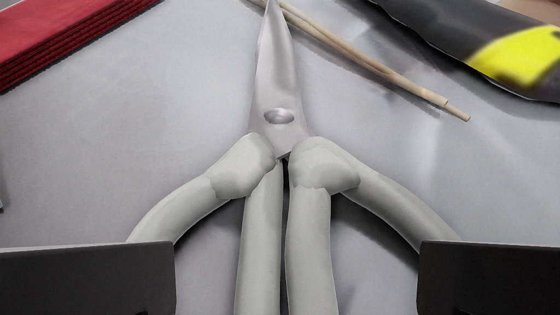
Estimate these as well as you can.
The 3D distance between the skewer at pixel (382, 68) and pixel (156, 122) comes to 3.4 inches.
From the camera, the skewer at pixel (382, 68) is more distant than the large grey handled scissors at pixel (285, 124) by 1.0 inches.
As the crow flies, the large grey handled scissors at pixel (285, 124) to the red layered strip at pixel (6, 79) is 4.4 inches.
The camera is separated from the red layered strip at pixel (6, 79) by 5.8 inches.
